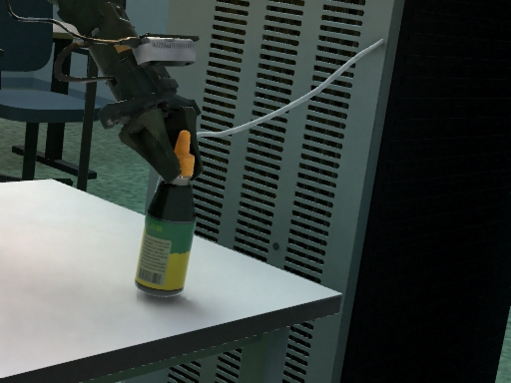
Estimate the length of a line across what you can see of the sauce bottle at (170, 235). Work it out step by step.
Physical size ~ 5.4 cm
Edge pixels: (142, 230), (192, 239)
Size in the image = sqrt((192 - 142)**2 + (239 - 230)**2) = 51 px
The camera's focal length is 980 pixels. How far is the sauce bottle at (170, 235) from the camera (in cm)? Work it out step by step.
Distance from the camera = focal length * physical size / size in the image = 980 * 5.4 / 51 = 103.8 cm
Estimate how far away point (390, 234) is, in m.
1.417
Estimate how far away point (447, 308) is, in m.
1.600
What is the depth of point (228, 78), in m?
1.519
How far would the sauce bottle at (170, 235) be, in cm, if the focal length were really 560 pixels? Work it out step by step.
Distance from the camera = focal length * physical size / size in the image = 560 * 5.4 / 51 = 59.3 cm
